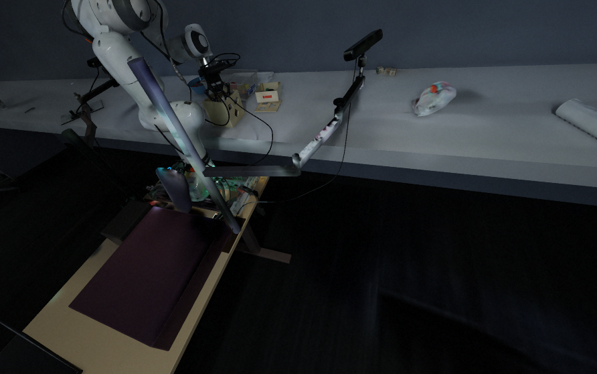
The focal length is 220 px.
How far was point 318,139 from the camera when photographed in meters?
0.62

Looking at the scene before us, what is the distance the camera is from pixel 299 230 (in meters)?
1.93

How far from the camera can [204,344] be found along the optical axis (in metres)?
1.42

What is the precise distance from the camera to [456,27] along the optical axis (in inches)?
47.20

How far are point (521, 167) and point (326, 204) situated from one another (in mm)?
1376

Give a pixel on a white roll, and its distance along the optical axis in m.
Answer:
[587, 122], 0.864 m

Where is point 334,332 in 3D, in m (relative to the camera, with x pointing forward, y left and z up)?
(1.417, -0.227, -0.933)

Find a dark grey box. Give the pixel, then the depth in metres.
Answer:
(117, 230), 0.807 metres

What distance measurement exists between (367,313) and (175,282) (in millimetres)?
1282

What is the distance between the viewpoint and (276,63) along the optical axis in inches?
60.91

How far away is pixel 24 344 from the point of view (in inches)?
24.99

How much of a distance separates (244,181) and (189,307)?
0.55 m

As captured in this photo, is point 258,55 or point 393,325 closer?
point 393,325

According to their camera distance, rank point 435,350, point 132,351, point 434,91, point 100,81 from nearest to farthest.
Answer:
point 132,351
point 434,91
point 435,350
point 100,81

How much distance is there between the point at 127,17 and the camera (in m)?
0.55

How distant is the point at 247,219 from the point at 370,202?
1.43m

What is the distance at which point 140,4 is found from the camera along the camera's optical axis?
56.0cm

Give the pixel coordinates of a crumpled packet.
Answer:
(441, 89)

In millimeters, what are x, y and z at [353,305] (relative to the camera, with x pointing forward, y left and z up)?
(1510, -362, -808)

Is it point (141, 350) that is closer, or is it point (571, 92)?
point (141, 350)
